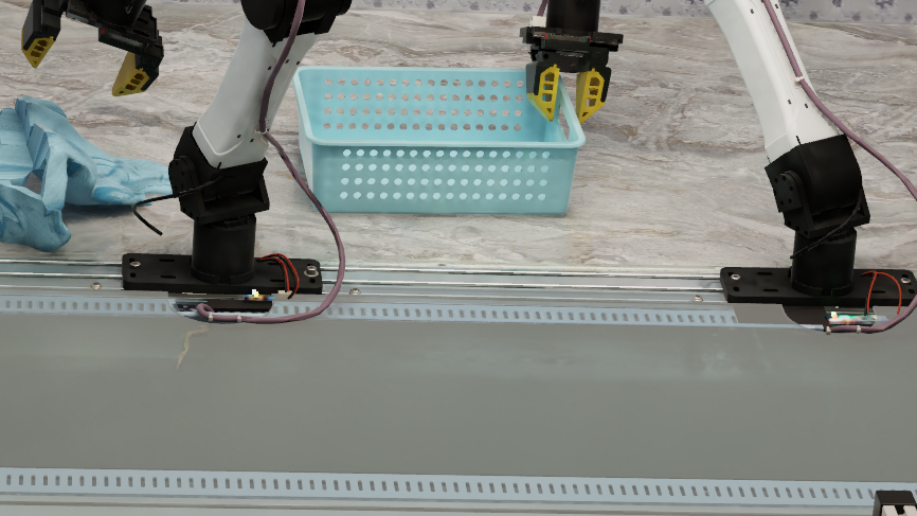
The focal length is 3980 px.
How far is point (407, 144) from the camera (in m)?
4.138
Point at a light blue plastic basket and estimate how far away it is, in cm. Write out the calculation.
Position in the image: (359, 180)
Edges: (298, 139), (585, 141)
Size in pixels = √((585 − 298)² + (141 − 139)²) = 287 px
Real size ≈ 30.1 cm
Depth = focal length × real size ÷ size in pixels = 3980 × 30.1 ÷ 287 = 417.4 cm
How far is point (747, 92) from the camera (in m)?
4.557
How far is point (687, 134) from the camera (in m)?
4.434
